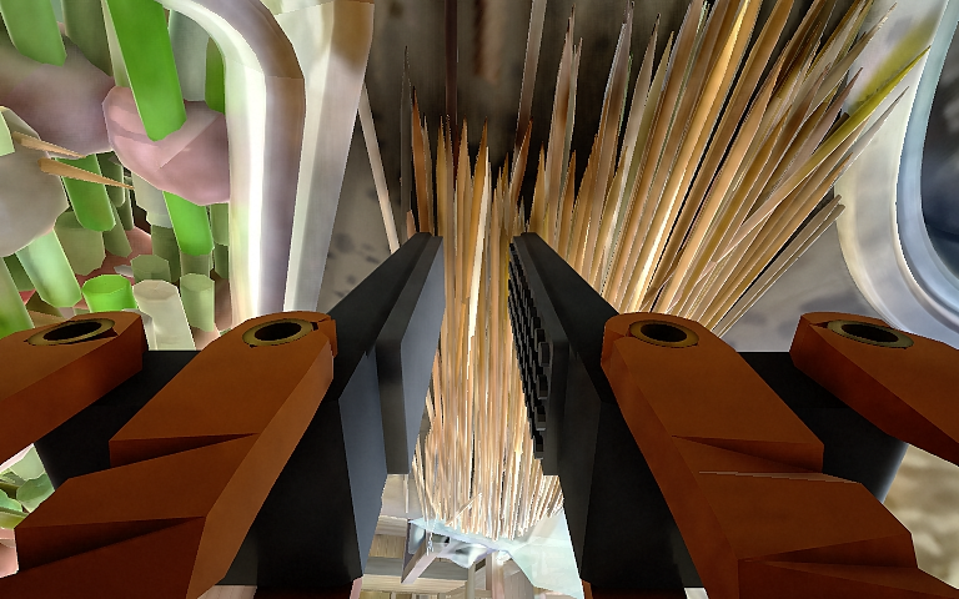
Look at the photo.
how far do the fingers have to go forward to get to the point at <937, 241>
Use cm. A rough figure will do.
8 centimetres

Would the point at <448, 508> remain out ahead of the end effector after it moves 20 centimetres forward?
no

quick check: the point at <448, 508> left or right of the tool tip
left

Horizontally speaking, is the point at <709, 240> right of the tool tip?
yes

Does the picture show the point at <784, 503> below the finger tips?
yes

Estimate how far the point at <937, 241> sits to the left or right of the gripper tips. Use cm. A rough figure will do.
20 centimetres to the right

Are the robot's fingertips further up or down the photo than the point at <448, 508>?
up

